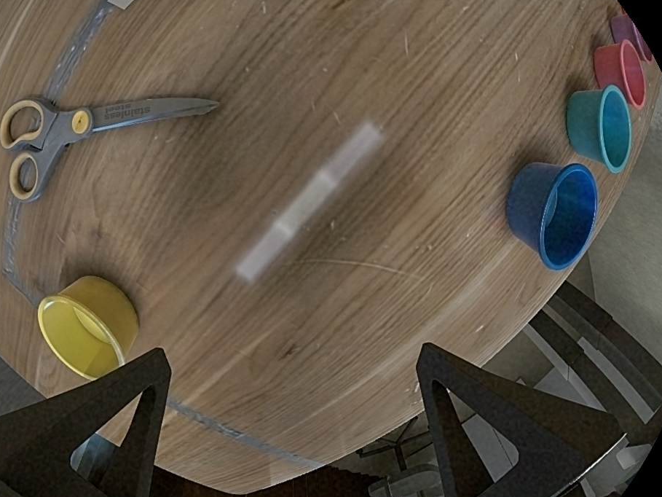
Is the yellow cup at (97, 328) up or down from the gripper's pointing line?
Go down.
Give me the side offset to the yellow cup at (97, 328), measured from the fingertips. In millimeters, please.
Roughly 175 mm left.
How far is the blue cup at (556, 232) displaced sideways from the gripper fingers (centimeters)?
22.2 cm right or so.
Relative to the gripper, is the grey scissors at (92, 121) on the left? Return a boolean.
true
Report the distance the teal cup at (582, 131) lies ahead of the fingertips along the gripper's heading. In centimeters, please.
7.6 cm ahead.
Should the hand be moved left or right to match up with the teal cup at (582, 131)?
Right, judging by the image.
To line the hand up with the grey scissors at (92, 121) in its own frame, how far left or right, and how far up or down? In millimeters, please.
Move 126 mm left and 100 mm up.
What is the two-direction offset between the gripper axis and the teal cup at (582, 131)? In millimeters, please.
Go 232 mm right and 116 mm up.
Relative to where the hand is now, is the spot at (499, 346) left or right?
Right, as far as I can tell.
